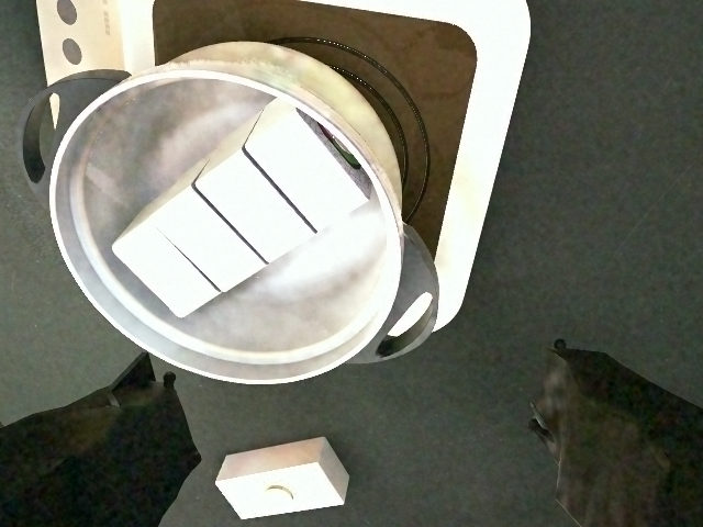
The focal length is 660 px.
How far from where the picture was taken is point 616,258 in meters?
0.290

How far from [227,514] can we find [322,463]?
0.111m

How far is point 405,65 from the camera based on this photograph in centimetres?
22.3

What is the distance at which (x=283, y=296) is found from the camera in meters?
0.272

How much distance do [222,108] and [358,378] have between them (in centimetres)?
17.2

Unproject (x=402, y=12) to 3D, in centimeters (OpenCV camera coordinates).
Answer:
(1.7, -8.2, 21.5)

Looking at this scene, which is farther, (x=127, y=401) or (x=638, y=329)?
(x=638, y=329)

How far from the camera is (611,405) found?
7.7 cm

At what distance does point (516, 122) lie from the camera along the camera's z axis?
0.263m

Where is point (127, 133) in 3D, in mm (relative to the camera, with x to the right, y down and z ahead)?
(-81, -47, 238)

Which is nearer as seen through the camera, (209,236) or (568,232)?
(209,236)

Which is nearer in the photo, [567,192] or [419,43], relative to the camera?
[419,43]

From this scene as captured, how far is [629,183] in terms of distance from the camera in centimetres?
27.0

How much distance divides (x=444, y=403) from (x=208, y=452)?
155 mm

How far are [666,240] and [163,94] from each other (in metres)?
0.214

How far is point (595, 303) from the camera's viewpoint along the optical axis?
304 mm

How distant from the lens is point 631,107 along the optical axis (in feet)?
0.830
